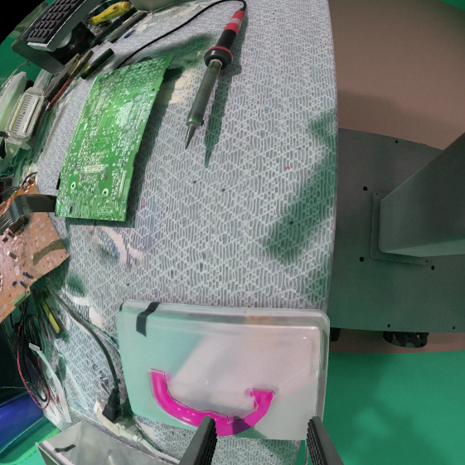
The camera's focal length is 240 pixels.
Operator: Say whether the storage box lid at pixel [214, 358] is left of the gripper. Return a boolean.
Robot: True
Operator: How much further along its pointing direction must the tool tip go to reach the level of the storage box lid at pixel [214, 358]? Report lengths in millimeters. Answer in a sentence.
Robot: Along where the gripper points, the separation between its tips and the storage box lid at pixel [214, 358] is 23 mm.
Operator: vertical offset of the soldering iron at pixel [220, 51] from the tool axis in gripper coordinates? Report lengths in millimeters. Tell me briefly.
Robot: Move the gripper 298 mm up.
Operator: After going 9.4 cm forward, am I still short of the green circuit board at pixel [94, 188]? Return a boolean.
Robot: False
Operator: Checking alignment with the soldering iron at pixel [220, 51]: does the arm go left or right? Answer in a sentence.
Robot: The soldering iron at pixel [220, 51] lies to the gripper's left.
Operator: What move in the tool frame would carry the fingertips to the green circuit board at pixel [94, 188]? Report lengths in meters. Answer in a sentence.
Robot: It's 0.159 m to the left, 0.181 m up and 0.043 m forward.
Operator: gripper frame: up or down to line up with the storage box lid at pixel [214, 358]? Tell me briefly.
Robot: Shift up.
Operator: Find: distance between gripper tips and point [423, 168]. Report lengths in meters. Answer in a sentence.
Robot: From the fingertips, the distance to point [423, 168] comes to 0.421 m.
